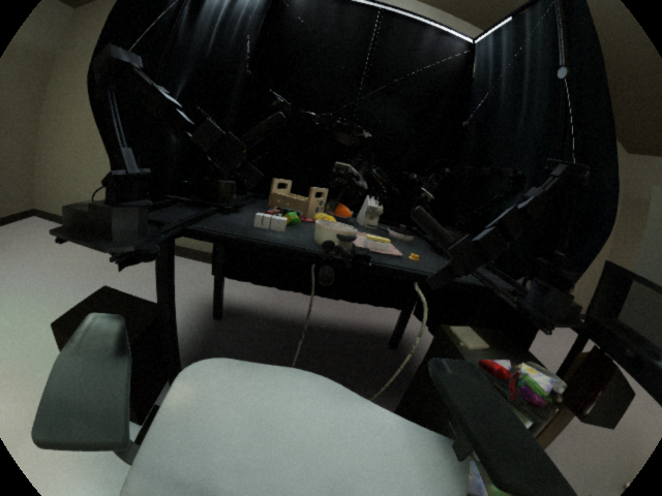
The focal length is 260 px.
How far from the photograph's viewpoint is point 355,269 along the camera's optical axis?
2.124ft

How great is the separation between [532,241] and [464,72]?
110.6cm

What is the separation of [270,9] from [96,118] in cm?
122.7

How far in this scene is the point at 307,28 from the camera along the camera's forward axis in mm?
1067

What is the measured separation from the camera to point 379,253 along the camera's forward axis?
2.480 ft

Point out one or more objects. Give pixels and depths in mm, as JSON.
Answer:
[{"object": "white toy knife block", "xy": [369, 219], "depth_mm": 1110}]

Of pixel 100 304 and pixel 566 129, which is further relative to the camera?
pixel 100 304

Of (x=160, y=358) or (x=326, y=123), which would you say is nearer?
(x=326, y=123)

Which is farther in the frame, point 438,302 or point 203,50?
point 438,302

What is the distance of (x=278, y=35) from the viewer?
3.513ft

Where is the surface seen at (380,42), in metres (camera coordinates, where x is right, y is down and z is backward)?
(0.269, -1.122, -1.115)

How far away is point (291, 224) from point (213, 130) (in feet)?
1.689

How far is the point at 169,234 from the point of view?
0.501 metres

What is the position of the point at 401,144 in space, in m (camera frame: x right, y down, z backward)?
(0.374, -0.548, -1.280)

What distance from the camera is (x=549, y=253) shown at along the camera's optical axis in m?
0.638

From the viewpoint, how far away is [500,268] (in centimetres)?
94.7

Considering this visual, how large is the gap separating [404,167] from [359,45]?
0.728m

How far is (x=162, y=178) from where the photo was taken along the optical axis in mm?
710
